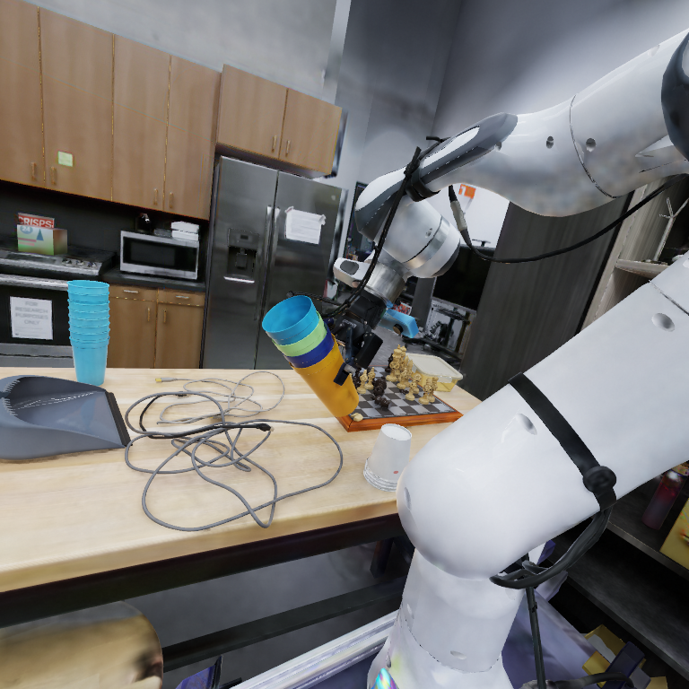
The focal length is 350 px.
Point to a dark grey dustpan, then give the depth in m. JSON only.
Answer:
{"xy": [30, 401], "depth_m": 0.706}

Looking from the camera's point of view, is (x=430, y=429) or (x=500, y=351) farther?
(x=500, y=351)

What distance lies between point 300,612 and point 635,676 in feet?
2.70

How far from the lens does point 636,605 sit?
1.15 metres

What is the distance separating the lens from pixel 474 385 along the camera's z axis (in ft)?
4.94

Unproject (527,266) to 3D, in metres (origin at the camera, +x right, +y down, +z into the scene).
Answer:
(0.682, -0.292, 1.320)

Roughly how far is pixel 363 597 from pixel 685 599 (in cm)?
111.0

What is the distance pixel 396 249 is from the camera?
21.49 inches

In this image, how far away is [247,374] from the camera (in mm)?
1043

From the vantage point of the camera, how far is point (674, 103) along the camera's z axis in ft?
0.71

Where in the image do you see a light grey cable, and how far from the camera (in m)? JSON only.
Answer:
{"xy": [167, 379], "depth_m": 0.904}

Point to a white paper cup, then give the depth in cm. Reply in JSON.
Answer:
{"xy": [384, 468], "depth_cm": 65.0}

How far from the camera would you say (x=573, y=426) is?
0.802ft

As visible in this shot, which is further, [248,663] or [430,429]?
[248,663]

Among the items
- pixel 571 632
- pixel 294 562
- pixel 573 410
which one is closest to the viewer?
pixel 573 410

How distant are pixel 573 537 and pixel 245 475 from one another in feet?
4.71

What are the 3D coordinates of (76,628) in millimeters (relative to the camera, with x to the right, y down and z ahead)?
(-399, 423, 528)

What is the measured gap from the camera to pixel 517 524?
239mm

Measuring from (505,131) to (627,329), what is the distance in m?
0.25

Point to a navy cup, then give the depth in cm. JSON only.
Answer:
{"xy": [325, 351], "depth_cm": 56.9}

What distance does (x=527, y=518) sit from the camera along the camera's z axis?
0.24 meters
